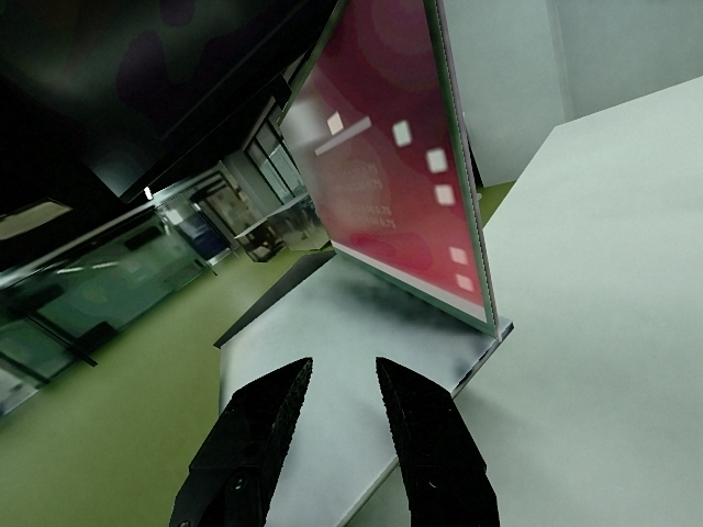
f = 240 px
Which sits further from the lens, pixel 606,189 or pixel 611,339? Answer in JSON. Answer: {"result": "pixel 606,189"}
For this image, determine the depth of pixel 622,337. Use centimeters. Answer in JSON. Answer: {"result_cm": 24.9}
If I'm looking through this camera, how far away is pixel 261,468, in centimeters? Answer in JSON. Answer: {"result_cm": 8.4}
